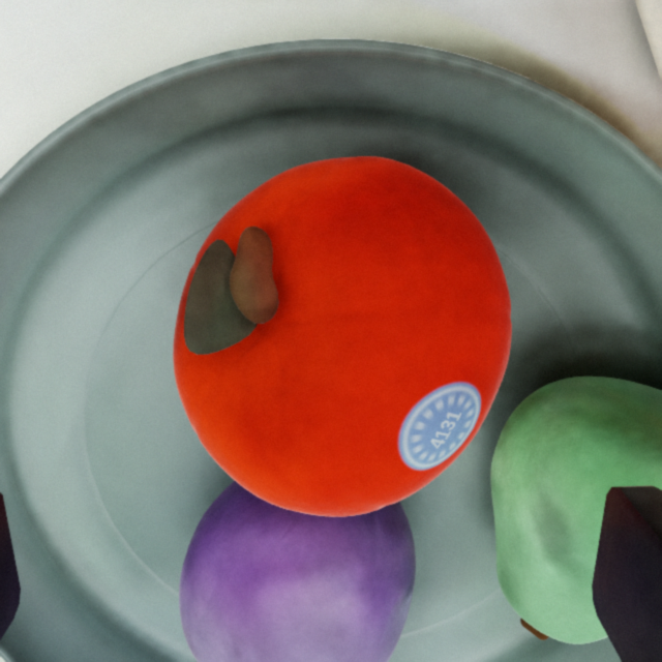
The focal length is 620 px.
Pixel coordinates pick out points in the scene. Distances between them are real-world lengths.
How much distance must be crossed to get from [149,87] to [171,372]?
0.093 meters

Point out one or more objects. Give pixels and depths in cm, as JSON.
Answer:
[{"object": "red toy fruit", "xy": [395, 317], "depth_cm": 11.6}]

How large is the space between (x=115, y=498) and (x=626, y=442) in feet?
0.549

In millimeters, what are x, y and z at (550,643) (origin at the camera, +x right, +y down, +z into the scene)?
(81, 116, 228)

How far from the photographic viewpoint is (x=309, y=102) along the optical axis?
165 mm

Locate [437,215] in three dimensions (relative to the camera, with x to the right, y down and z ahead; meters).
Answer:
(0.021, -0.023, 0.124)

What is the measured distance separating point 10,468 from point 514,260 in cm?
18.0

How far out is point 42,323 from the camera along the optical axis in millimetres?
197

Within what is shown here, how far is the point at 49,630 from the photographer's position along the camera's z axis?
0.215 m

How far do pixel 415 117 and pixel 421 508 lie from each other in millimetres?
132

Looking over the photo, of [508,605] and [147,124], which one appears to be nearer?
[147,124]

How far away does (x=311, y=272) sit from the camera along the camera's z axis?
0.123m

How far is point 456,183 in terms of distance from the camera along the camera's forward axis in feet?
0.595

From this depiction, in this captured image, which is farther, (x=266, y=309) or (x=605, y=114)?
(x=605, y=114)

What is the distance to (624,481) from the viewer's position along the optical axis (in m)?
0.150

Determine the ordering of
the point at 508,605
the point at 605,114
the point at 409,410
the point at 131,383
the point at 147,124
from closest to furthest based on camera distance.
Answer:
1. the point at 409,410
2. the point at 147,124
3. the point at 605,114
4. the point at 131,383
5. the point at 508,605

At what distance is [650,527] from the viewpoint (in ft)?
0.248

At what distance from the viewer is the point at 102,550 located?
22.6 centimetres
